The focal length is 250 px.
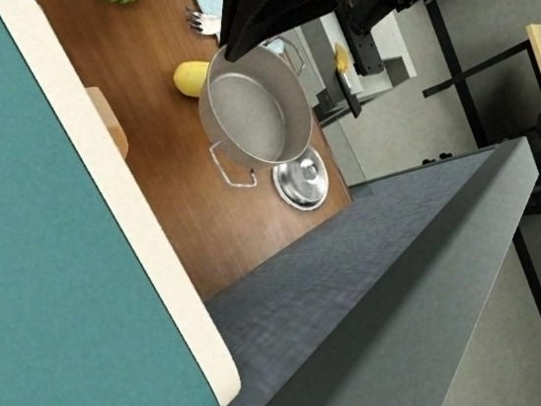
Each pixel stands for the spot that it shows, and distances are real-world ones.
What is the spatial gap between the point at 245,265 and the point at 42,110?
0.712 feet

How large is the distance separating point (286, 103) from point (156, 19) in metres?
0.17

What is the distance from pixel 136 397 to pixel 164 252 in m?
0.04

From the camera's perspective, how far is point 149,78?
241 mm

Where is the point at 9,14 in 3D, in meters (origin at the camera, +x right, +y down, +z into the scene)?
(-0.073, -0.053, 0.069)

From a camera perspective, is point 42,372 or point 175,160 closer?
point 42,372

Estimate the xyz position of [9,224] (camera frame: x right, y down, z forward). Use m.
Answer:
(-0.066, 0.005, 0.062)

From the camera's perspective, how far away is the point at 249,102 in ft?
0.69

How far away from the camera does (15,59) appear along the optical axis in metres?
0.07

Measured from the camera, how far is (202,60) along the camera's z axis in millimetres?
278

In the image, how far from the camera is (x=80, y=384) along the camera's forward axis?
0.06 meters

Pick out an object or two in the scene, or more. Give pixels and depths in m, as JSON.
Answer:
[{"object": "grey pot", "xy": [254, 112], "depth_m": 0.210}]

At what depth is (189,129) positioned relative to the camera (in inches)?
10.03

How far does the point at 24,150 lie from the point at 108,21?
0.780ft

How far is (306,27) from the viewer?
43.4 cm

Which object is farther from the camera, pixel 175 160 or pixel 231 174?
pixel 231 174

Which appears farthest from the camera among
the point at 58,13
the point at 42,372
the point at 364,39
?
the point at 364,39

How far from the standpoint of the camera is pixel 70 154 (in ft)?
0.23
